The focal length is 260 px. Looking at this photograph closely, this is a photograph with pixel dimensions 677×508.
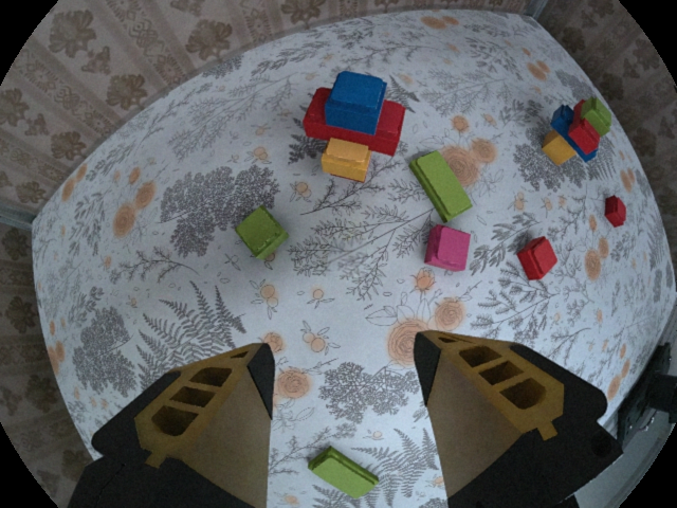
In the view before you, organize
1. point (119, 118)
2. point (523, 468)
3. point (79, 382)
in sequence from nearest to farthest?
point (523, 468) → point (79, 382) → point (119, 118)

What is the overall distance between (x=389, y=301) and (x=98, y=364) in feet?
1.149

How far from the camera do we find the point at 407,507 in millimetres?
179

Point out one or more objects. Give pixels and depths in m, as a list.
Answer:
- small blue toy brick (358, 100): 0.128 m
- long red toy brick (316, 112): 0.148 m
- long green toy brick (343, 467): 0.177 m
- small orange toy brick (559, 153): 0.216 m
- small green toy brick (262, 225): 0.197 m

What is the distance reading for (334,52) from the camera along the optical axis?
252mm

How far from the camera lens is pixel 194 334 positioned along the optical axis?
0.209 meters

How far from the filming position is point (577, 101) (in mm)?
250

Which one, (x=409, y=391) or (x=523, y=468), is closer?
(x=523, y=468)

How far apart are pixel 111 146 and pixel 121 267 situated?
0.181m

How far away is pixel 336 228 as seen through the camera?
22.1 cm

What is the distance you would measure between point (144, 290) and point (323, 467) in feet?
0.798

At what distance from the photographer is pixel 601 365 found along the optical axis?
0.637 feet

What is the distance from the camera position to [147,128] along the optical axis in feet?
0.796

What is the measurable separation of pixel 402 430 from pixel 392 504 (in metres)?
0.105

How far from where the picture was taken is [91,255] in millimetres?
221

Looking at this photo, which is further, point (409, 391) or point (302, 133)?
point (302, 133)

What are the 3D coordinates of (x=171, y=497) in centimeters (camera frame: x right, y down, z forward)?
(-2.8, 4.2, 2.4)

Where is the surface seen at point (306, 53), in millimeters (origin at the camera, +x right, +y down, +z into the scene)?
(-40, -247, 253)
